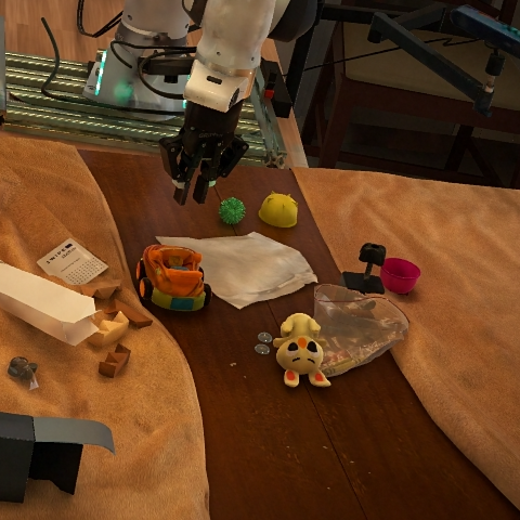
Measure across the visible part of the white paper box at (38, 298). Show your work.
Real size ≈ 6.0 cm
Endpoints: (27, 322), (48, 280)
Size in pixels = √((48 - 27)² + (322 - 280)²) = 47 px
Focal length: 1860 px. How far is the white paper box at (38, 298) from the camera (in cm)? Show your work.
Depth = focal length · real size / size in pixels = 1860 · 6.0 / 47 = 237.4 cm
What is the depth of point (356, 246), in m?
2.794
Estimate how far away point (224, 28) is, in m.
2.449
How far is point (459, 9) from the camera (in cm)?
297.4
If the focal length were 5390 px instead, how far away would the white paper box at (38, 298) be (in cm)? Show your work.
Depth = focal length · real size / size in pixels = 5390 · 6.0 / 47 = 688.1 cm
